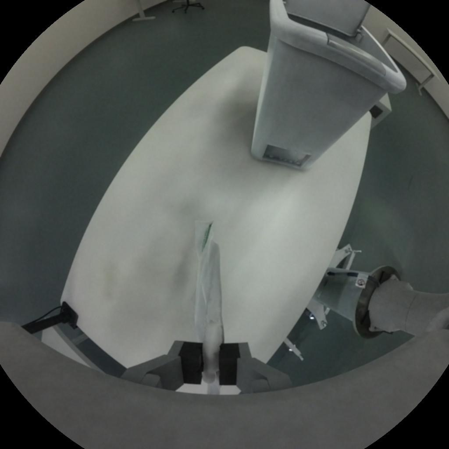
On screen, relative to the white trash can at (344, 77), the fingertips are lower.
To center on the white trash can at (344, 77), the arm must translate right.
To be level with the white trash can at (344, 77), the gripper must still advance 0.02 m.
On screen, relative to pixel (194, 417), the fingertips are higher.
